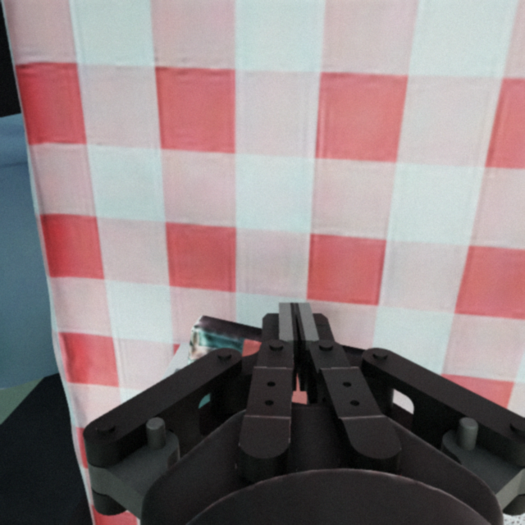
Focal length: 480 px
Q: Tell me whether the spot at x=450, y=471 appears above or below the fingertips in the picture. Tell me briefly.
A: The spot at x=450, y=471 appears below the fingertips in the picture.
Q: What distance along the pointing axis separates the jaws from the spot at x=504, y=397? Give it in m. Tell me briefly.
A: Approx. 0.050 m.
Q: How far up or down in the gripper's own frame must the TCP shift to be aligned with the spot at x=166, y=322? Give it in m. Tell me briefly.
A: Move the gripper 0.038 m down.
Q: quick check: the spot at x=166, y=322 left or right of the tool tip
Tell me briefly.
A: For the spot at x=166, y=322, it's left.
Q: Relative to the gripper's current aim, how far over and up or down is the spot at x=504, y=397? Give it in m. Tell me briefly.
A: 0.127 m right and 0.071 m down should do it.
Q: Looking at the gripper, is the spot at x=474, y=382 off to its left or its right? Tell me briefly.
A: Should be right.
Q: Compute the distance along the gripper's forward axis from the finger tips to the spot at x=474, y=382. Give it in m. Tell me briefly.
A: The spot at x=474, y=382 is 0.052 m ahead.
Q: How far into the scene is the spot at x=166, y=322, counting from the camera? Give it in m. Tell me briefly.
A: It's 0.298 m away.
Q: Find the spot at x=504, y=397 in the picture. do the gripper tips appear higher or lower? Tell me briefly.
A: The gripper tips are higher in the picture.
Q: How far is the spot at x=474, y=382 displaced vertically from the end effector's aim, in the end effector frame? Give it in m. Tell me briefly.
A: Roughly 0.062 m down.
